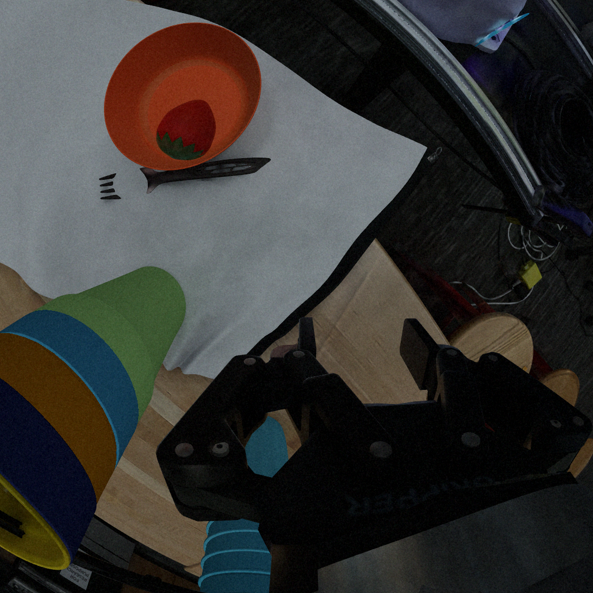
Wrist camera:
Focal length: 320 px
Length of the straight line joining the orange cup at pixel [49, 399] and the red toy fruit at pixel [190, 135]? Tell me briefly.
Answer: Around 18.6 centimetres, point to point.
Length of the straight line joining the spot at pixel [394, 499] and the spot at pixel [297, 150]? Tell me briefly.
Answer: Around 24.7 centimetres, point to point.
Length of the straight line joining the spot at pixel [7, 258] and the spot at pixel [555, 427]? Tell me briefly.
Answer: Around 43.9 centimetres, point to point.
